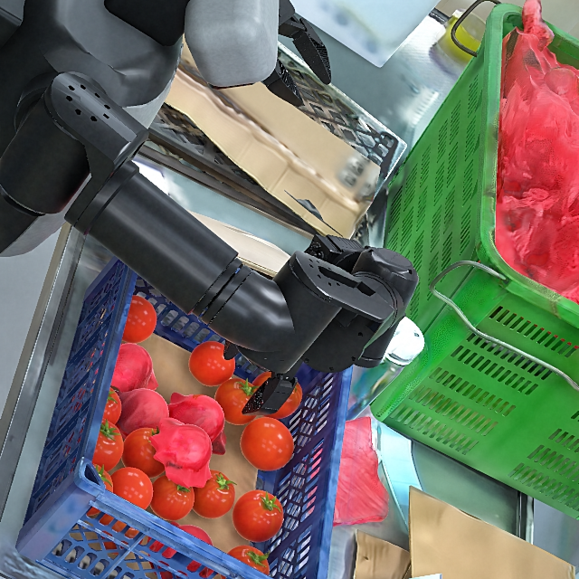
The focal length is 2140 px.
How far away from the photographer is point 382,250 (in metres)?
2.51

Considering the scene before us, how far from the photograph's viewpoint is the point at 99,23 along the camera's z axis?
2.33 m

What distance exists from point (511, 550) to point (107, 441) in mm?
691

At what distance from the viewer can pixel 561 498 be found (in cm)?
318.8

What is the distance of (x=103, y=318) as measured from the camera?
2.76 metres

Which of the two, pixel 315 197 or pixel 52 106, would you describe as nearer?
pixel 52 106

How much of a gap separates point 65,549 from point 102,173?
57.9 centimetres

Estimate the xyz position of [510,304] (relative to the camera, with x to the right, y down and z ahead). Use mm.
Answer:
(300, 20, 2903)

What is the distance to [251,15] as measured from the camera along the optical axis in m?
2.30

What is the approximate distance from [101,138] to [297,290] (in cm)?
25.8

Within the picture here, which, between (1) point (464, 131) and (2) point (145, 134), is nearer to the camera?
(2) point (145, 134)

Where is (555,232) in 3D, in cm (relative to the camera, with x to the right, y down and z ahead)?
(37.1, -8.0, 299.4)

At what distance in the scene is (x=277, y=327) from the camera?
223.4 centimetres

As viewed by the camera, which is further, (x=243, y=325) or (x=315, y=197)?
(x=315, y=197)

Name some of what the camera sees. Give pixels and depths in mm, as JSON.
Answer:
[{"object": "green crate", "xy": [436, 200], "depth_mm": 3220}, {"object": "blue crate", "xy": [71, 496], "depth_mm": 2452}]

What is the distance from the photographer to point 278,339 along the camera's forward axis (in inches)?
88.36

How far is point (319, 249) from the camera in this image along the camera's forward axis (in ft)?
8.40

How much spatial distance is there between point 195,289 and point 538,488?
3.562 feet
